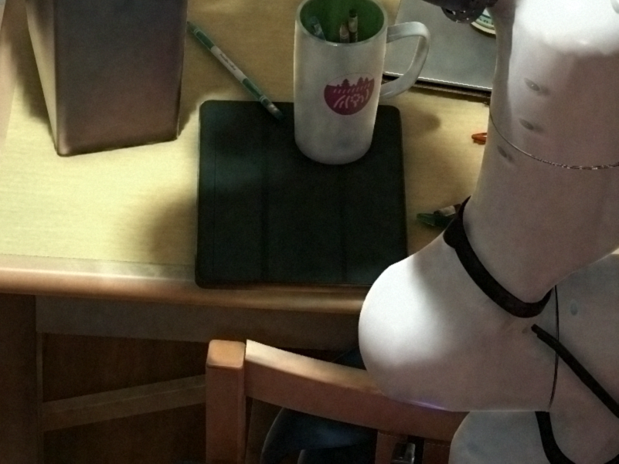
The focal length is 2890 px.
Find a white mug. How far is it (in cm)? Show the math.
Position in the image: (343, 105)
Edge pixels: (293, 76), (418, 76)
Span in the image = 418 - 293 = 125 px
Physical span ~ 12.3 cm
Distance from the camera = focal length * physical span / span in the image = 2890 * 12.3 / 125 = 284.4 cm
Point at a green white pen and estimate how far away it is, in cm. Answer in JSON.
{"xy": [224, 62], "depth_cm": 283.1}
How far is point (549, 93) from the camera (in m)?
1.815
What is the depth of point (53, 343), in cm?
360.9
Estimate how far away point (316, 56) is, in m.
2.632
